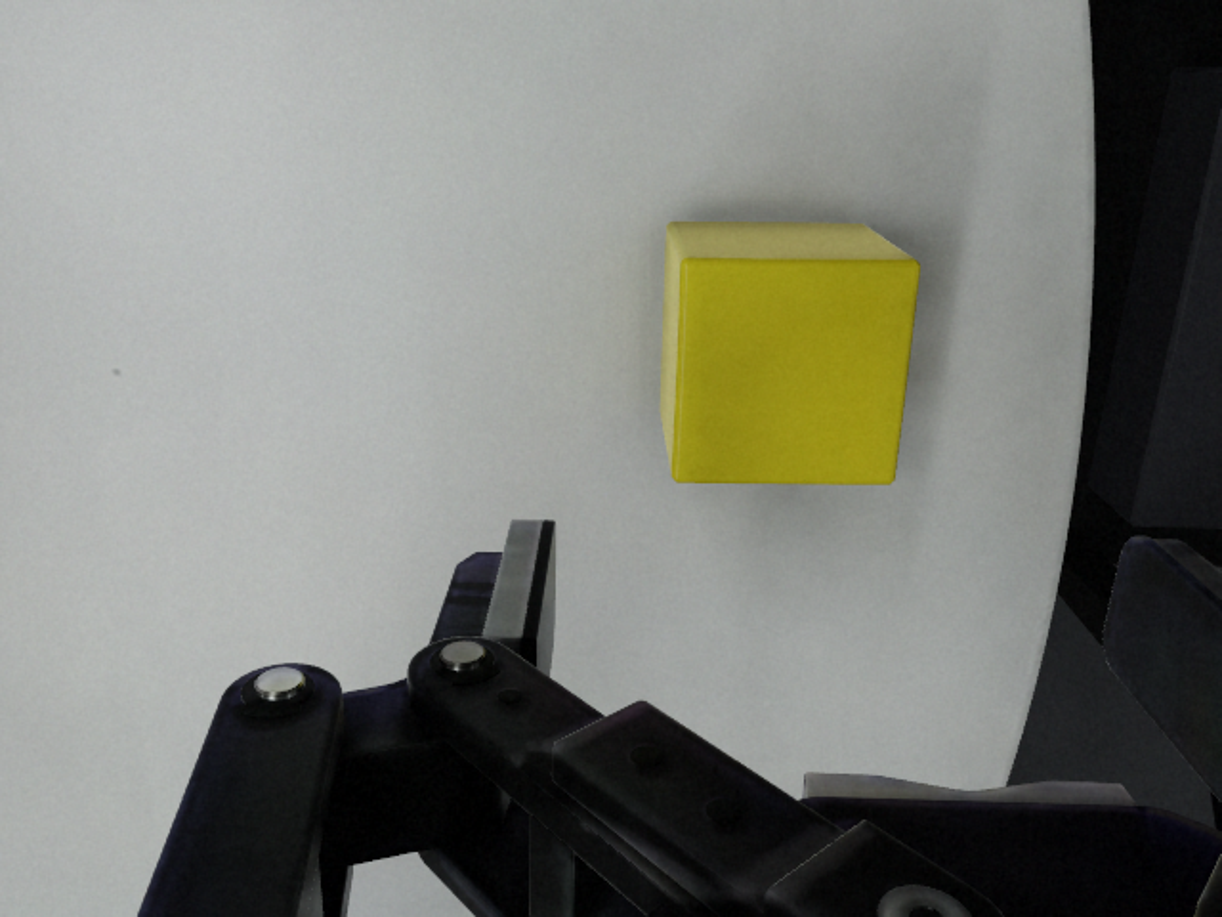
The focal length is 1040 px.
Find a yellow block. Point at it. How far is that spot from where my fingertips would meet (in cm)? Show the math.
Where the fingertips would meet: at (817, 543), depth ≈ 17.2 cm
Yellow block: at (753, 381), depth ≈ 21.8 cm
Forward = object depth - fingertip depth = 21.8 - 17.2 = 4.6 cm
Right of the fingertips ≈ -0.4 cm
Down from the fingertips ≈ -3.0 cm
Straight-line distance = √(forward² + right² + down²) = √(4.6² + (-0.4)² + (-3.0)²) = 5.5 cm
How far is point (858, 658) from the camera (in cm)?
29.9
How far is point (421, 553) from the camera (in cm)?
28.8
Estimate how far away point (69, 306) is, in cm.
26.3
